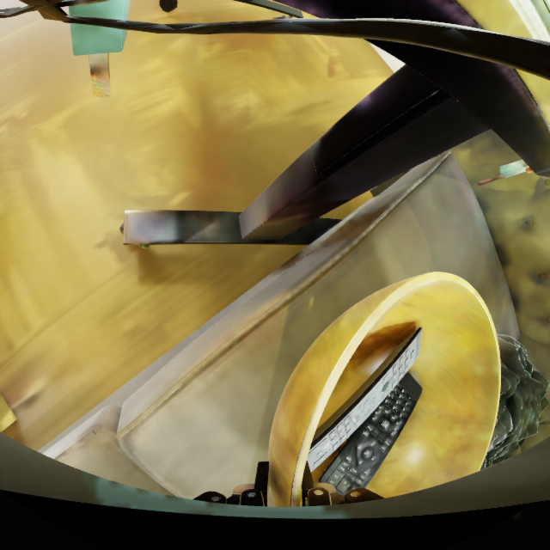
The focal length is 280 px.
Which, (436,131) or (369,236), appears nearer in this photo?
(436,131)

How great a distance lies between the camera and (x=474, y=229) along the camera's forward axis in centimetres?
49.1

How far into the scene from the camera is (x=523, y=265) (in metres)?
0.528

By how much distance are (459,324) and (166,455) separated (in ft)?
1.122

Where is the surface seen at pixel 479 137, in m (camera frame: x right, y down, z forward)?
(0.462, -0.311, 0.468)

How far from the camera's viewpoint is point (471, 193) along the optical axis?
52.5 cm

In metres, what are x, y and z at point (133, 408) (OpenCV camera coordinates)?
(-0.160, 0.151, 0.268)

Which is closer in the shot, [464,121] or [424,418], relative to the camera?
[464,121]

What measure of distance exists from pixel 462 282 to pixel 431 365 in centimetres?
13.5

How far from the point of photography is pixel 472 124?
0.206 metres

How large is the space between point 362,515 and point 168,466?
315 mm

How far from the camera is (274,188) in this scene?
1.516 ft

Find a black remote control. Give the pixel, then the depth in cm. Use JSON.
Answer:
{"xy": [400, 401], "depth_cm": 27.4}

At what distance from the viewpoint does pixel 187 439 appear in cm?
24.6

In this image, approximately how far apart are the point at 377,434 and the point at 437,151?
322 millimetres

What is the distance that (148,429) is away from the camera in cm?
23.6

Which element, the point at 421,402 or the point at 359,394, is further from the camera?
the point at 421,402

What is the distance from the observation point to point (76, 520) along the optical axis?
1.2 centimetres
